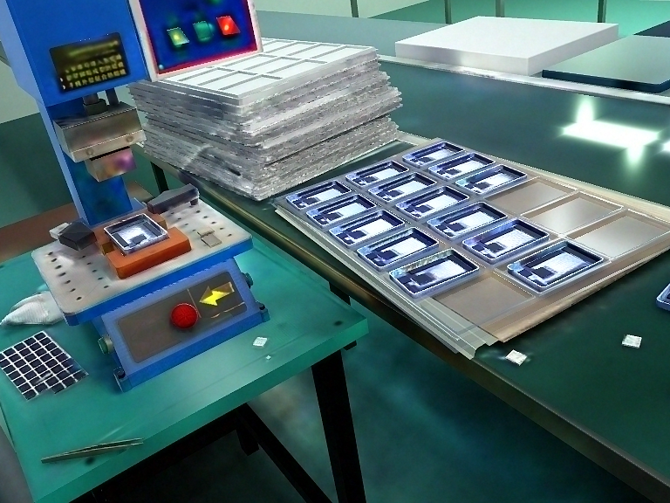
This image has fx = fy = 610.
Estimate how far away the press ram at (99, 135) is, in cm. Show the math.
Physical size ≈ 10.6 cm
Opposite edges: (62, 149), (140, 121)
Apparent size = √((140 − 62)² + (149 − 121)²) = 83 px
Distance from the camera = focal length × physical size ÷ apparent size = 610 × 10.6 ÷ 83 = 77.9 cm
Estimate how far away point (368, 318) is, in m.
2.08
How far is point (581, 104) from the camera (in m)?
1.31
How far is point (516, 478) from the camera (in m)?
1.44
